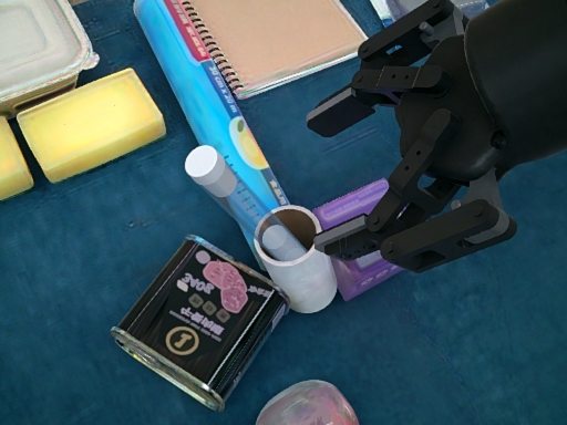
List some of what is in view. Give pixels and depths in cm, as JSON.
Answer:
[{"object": "clear cylinder", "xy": [246, 206], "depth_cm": 39.1}, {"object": "black tin can", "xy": [208, 300], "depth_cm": 46.9}, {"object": "yellow sponge", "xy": [99, 112], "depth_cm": 55.7}]

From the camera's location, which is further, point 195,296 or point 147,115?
point 147,115

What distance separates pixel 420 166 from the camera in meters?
0.309

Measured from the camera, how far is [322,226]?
511mm

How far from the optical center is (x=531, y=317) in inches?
21.10

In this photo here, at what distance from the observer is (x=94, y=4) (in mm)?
662

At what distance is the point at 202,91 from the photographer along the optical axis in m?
0.564

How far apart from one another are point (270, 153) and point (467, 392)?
0.862 feet

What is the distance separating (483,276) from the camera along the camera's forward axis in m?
0.550

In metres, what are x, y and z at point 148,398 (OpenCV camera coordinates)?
(-0.099, 0.138, 0.481)

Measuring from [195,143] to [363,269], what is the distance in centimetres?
20.1

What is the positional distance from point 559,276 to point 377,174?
0.179m

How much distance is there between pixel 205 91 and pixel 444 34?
0.882 ft

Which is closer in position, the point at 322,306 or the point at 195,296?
the point at 195,296

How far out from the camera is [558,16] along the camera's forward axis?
0.257m

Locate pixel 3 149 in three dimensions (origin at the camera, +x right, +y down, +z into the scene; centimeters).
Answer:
(-22.8, -5.1, 53.1)

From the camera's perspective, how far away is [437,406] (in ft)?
1.624

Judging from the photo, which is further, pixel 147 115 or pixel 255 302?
pixel 147 115
